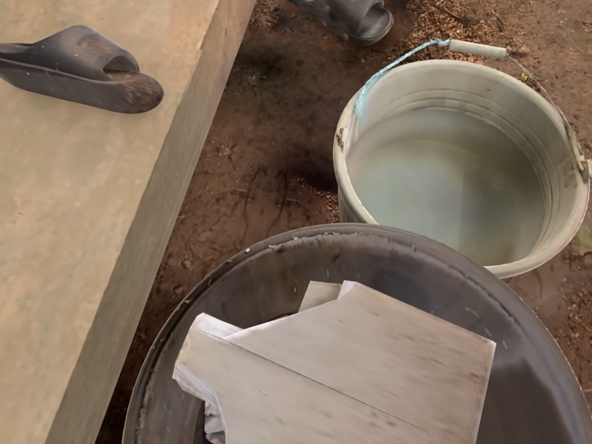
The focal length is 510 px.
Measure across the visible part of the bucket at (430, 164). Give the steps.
Real span ~ 31.8 cm
Edge pixels: (345, 107), (589, 194)
Apparent span = sqrt((589 - 345)**2 + (194 - 107)**2) = 259 px
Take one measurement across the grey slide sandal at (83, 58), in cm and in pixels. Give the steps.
Real span ~ 11.3 cm
Edge pixels: (74, 102), (91, 27)
Apparent span = sqrt((91 - 74)**2 + (102 - 27)**2) = 77 px
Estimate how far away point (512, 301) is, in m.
0.49
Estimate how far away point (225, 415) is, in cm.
39.5
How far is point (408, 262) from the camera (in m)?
0.54
